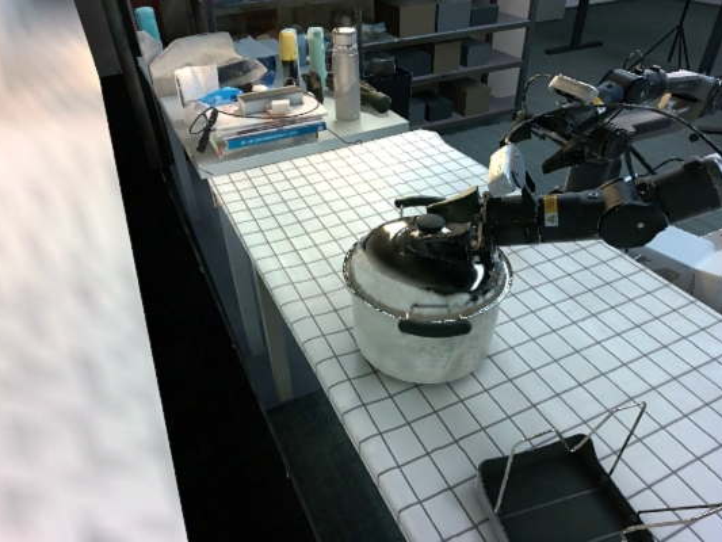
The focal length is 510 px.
- estimated 3D distance, the thin book @ (268,126) to the light grey flask @ (346,64): 28.2 centimeters
- estimated depth of the point at (694,473): 57.4 centimeters
- the silver pot @ (386,343) camera distance: 65.6 centimeters
